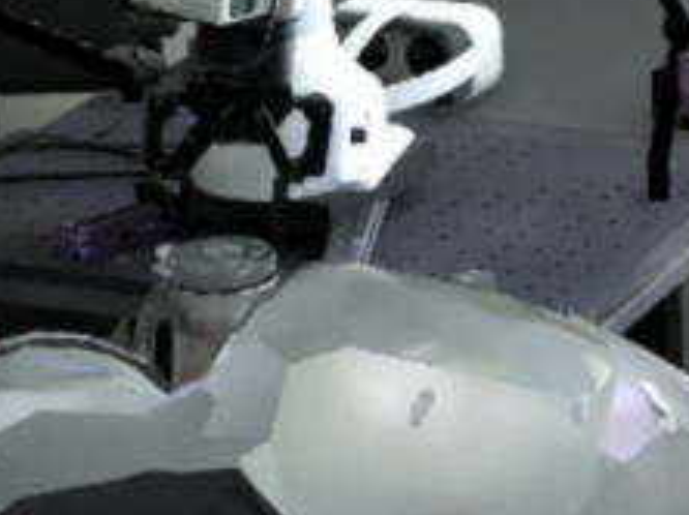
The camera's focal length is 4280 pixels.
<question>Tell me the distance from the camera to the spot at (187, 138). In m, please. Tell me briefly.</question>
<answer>3.2 m.</answer>
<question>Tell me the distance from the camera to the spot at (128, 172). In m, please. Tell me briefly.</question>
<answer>3.9 m.</answer>
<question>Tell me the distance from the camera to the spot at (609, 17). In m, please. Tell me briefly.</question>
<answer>4.4 m.</answer>
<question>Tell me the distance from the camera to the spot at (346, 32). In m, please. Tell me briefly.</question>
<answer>4.2 m.</answer>
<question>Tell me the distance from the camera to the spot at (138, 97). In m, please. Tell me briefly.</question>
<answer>4.1 m.</answer>
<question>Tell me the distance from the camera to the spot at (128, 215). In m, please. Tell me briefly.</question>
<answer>3.7 m.</answer>
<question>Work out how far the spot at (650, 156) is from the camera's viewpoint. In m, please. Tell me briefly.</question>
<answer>I'd say 3.8 m.</answer>
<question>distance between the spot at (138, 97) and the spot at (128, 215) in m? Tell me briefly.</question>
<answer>Somewhere around 0.4 m.</answer>
